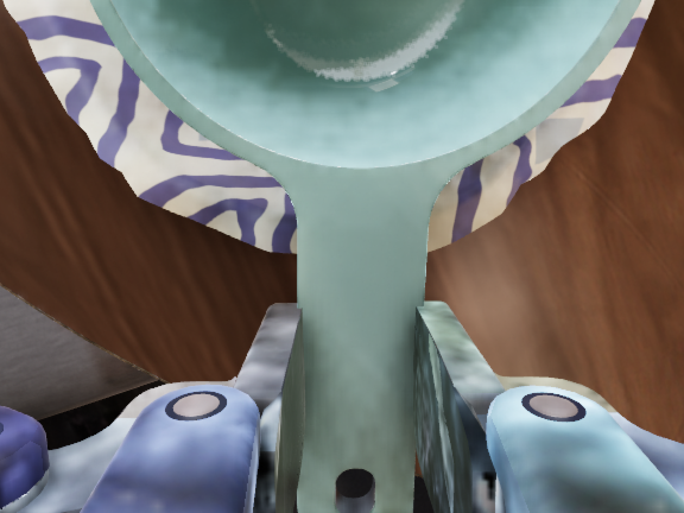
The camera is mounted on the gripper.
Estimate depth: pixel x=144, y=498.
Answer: Approx. 3.6 centimetres
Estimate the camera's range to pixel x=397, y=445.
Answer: Approx. 9.5 centimetres
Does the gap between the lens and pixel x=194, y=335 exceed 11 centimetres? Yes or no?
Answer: Yes
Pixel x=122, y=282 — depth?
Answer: Approx. 16.3 centimetres
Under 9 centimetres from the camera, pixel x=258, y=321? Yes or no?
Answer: No
